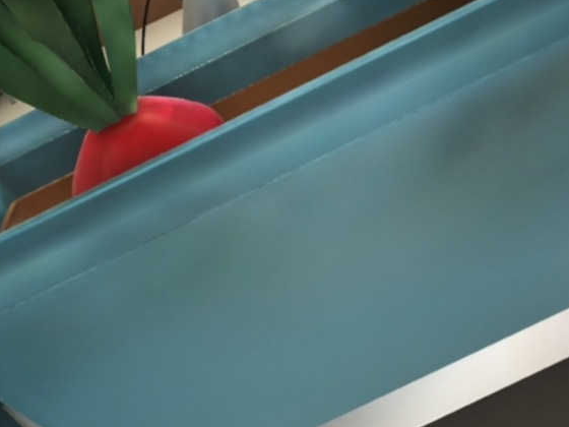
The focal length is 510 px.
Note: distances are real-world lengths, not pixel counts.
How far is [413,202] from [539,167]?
36 millimetres

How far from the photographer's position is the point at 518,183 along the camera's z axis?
0.137 meters

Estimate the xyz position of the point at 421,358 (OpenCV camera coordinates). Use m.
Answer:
(0.045, 0.048, 0.169)

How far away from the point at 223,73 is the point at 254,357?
10.0 cm

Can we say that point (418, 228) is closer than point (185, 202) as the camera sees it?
No

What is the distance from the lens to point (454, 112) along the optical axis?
0.119 meters

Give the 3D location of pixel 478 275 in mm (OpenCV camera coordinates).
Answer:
(58, 18, 153)

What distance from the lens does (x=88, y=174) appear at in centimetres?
13.0

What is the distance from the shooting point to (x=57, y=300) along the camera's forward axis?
0.118 metres

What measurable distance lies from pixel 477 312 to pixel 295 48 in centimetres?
11.0

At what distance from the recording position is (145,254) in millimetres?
118

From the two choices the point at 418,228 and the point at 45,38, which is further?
the point at 418,228

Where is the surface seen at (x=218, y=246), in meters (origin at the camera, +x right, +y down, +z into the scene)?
(-0.016, 0.008, 0.122)

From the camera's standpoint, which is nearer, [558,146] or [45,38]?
[45,38]

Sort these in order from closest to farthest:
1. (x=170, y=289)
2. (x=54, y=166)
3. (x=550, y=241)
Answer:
1. (x=170, y=289)
2. (x=550, y=241)
3. (x=54, y=166)

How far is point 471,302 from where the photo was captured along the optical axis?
16.0cm

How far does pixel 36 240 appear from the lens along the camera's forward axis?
10.5cm

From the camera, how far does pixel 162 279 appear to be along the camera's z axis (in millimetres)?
123

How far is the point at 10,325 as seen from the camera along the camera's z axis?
119 millimetres

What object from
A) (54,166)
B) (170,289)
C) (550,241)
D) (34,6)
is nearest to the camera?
(34,6)

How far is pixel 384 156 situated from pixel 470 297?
0.064 metres

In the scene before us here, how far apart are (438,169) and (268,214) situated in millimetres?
44

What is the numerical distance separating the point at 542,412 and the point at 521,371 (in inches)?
1.94
